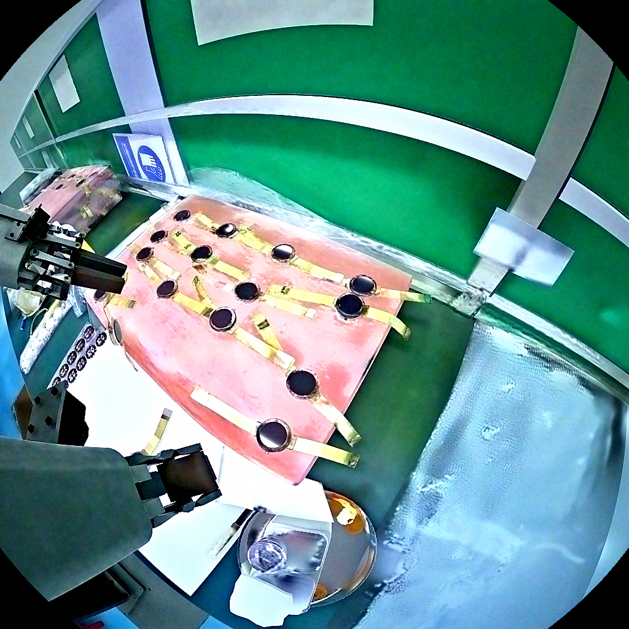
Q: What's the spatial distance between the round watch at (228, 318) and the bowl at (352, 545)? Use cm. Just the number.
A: 34.4
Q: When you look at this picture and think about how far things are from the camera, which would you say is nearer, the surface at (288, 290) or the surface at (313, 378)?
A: surface at (313, 378)
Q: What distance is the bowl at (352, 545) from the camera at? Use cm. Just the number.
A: 25.2
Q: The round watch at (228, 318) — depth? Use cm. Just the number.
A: 34.8
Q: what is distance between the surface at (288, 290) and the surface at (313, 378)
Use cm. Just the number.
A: 13.5
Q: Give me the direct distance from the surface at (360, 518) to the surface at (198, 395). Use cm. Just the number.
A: 25.5
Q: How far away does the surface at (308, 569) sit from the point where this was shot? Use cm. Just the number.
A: 18.5
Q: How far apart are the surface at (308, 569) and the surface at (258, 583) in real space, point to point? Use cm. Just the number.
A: 6.3
